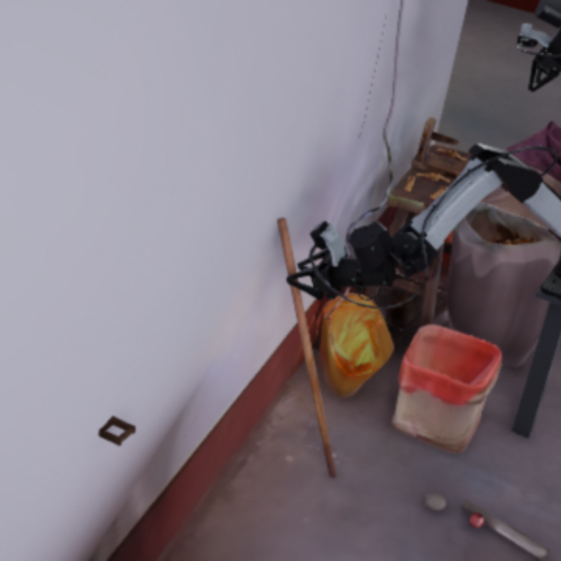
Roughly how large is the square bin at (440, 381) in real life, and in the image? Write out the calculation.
True size ~ 27.2 cm
Edges: (420, 441), (464, 333)
Size in pixels = sqrt((464 - 420)**2 + (441 - 333)**2) = 117 px
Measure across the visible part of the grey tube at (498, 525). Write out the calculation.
True size ~ 20.4 cm
Edges: (463, 503), (548, 556)
Size in pixels = sqrt((548 - 463)**2 + (556 - 503)**2) = 100 px
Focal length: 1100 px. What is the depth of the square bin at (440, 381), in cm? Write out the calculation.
Distance from the camera = focal length * true size / size in pixels = 1100 * 27.2 / 117 = 255.7 cm
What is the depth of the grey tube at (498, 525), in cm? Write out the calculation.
Distance from the camera = focal length * true size / size in pixels = 1100 * 20.4 / 100 = 224.4 cm
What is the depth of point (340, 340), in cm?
260.2
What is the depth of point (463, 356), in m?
2.579
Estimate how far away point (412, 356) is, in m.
2.502
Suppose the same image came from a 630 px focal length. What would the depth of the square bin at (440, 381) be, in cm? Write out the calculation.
Distance from the camera = focal length * true size / size in pixels = 630 * 27.2 / 117 = 146.5 cm
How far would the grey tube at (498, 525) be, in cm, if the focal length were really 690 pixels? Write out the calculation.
Distance from the camera = focal length * true size / size in pixels = 690 * 20.4 / 100 = 140.8 cm
